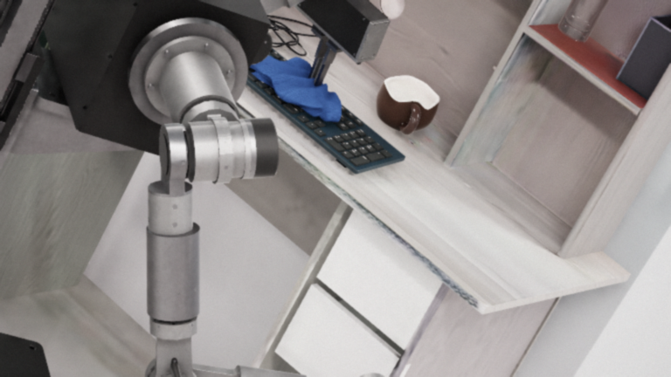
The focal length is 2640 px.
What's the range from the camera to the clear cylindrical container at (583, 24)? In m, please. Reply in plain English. I'd estimate 4.3 m.
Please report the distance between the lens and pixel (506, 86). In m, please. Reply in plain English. Close to 4.3 m.
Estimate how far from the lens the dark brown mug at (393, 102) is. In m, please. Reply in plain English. Its depth is about 4.4 m.
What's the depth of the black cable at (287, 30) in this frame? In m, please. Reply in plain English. 4.5 m from the camera.
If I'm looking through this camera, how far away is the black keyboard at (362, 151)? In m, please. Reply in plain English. 4.2 m from the camera.
